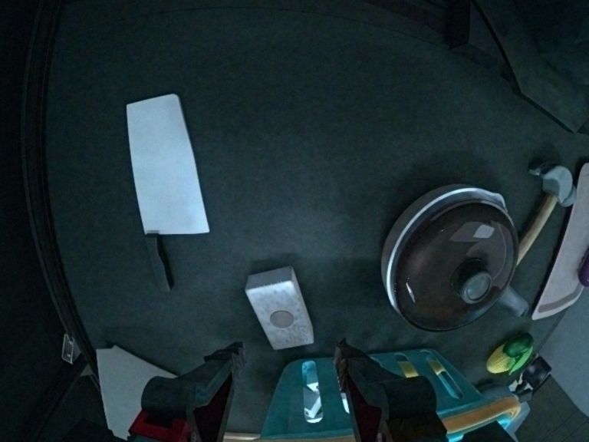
Operator: The brown lid at (439, 295) or the cleaver at (169, 150): which one is nearer the fingertips?
Robot: brown lid
Operator: Tell me the distance from the camera to the small white block at (262, 288). I need it in centimetres. Leave out the unit.
Robot: 18.5
Operator: Calculate the tool-frame translation, excluding approach, that aligns the gripper with the small white block at (262, 288). I need it in centimetres. Leave out the unit. Use signs: + is right and down.
Robot: -2.0, -2.7
Operator: In end-effector terms, how much left/right and up/down until the tool tip points at pixel (152, 366)? I need it in centimetres. Leave out the unit. Use signs: + is right and down.
Robot: -16.8, 10.0
Operator: State the distance between the gripper fingertips and pixel (231, 341). I need it in centimetres. Leave out the unit.
Robot: 11.4
